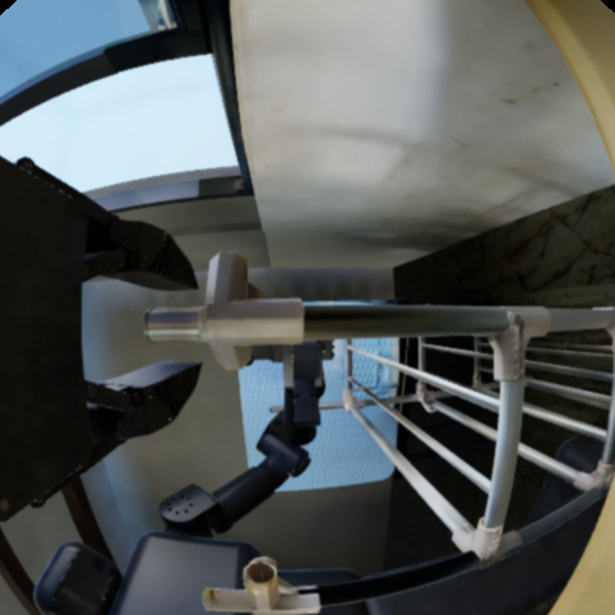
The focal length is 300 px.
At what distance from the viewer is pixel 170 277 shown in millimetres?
142

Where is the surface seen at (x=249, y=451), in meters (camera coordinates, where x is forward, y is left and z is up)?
(0.923, 0.197, -0.481)

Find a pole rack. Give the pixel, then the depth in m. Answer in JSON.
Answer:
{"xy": [437, 319], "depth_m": 0.181}

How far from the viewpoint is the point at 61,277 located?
0.198 feet

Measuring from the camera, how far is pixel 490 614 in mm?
206

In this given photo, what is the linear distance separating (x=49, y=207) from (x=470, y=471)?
13.78 inches

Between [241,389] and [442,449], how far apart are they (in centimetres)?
73.1

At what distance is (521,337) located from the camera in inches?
7.44

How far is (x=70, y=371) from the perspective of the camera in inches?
2.46

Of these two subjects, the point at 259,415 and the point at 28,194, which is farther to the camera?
the point at 259,415

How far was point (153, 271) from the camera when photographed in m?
0.127

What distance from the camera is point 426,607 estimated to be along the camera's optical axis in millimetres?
250

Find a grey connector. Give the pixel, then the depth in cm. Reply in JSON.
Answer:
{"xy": [223, 326], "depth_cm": 16.0}

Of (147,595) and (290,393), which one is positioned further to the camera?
(290,393)

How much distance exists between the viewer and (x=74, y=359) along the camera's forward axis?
6.4 centimetres

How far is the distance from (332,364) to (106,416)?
2.887 ft

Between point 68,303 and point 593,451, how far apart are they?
0.905 m

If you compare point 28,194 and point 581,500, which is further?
point 581,500

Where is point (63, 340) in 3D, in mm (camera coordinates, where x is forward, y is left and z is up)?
(61, 64, -7)
